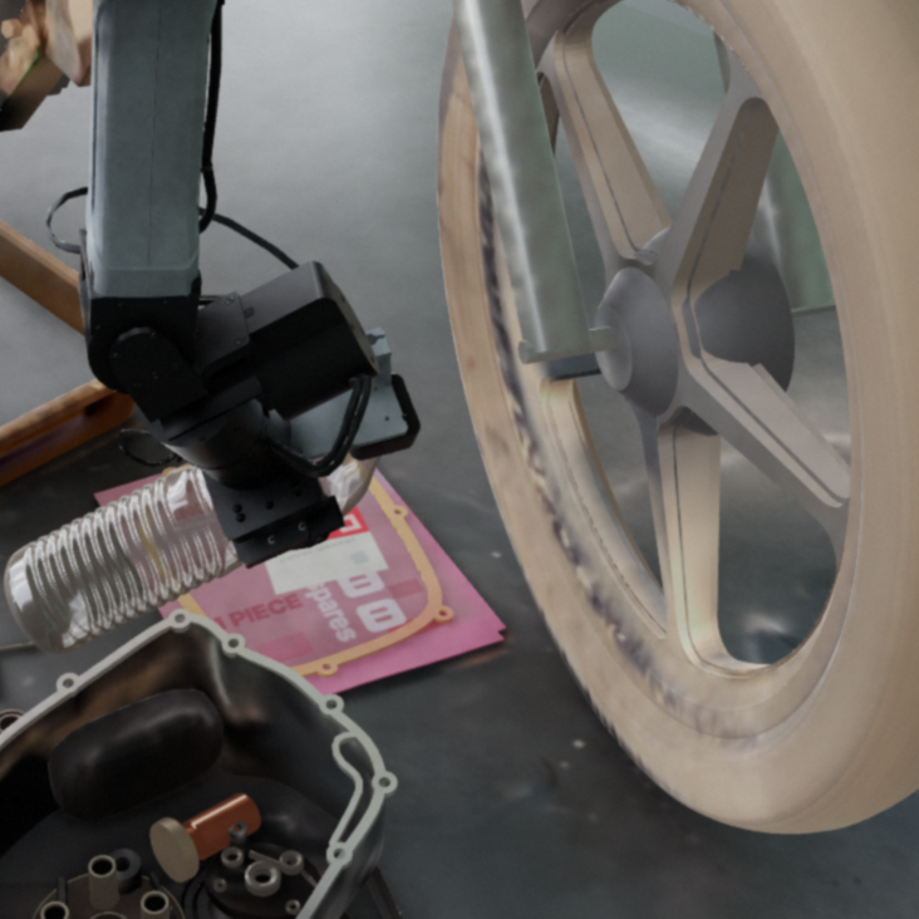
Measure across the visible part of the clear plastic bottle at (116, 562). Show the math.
Real size ~ 7.6 cm
Edges: (91, 512), (143, 615)
Size in pixels = sqrt((143 - 91)**2 + (615 - 512)**2) = 115 px
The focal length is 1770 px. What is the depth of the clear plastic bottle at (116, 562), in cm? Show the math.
Depth = focal length * real size / size in pixels = 1770 * 7.6 / 115 = 117.0 cm
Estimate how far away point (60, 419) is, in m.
1.374
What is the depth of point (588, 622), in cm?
117.4
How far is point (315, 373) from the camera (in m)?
0.956
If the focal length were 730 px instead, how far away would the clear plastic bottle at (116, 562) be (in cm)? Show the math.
Depth = focal length * real size / size in pixels = 730 * 7.6 / 115 = 48.2 cm
